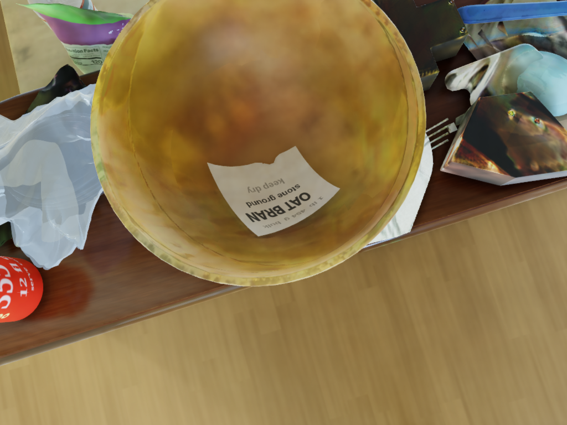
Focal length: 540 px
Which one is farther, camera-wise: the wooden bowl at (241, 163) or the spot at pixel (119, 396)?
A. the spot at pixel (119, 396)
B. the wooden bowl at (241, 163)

A.

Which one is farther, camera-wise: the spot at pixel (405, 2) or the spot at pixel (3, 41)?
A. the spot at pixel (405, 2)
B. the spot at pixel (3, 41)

B.

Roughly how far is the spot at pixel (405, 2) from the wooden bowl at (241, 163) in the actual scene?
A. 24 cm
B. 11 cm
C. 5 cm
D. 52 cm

A.

